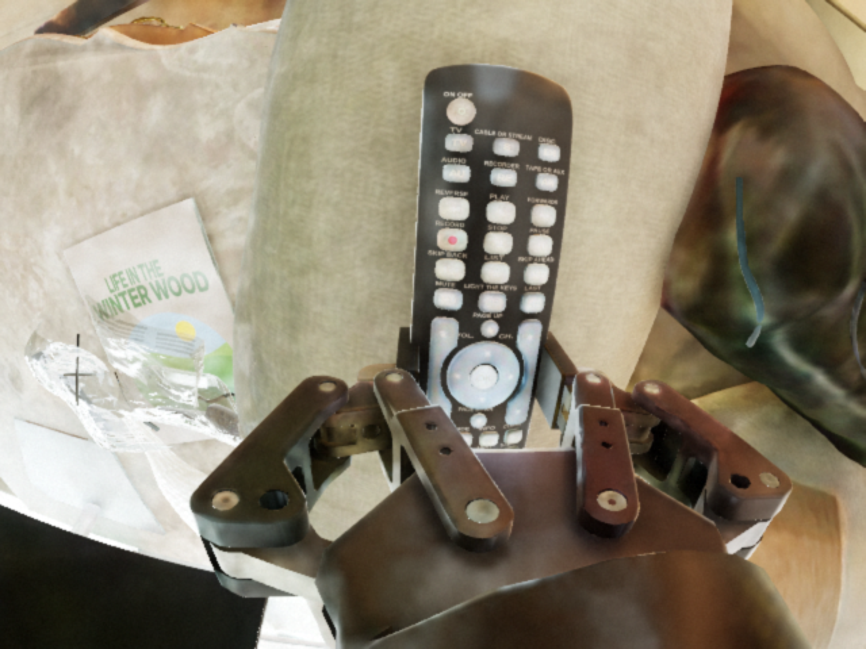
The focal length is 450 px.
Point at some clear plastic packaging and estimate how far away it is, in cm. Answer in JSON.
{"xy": [50, 357], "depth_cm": 28.0}
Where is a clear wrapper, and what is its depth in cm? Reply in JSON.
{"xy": [146, 354], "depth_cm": 30.7}
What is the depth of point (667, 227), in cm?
21.2
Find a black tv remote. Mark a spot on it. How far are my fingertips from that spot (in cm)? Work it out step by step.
Where the fingertips would meet: pixel (473, 349), depth ≈ 17.5 cm
Black tv remote: pixel (518, 154), depth ≈ 13.0 cm
Ahead = object depth - fingertip depth = 13.0 - 17.5 = -4.5 cm
Right of the fingertips ≈ 1.1 cm
Down from the fingertips ≈ -6.2 cm
Straight-line distance = √(ahead² + right² + down²) = √((-4.5)² + 1.1² + (-6.2)²) = 7.7 cm
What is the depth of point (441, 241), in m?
0.137
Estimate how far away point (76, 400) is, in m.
0.302
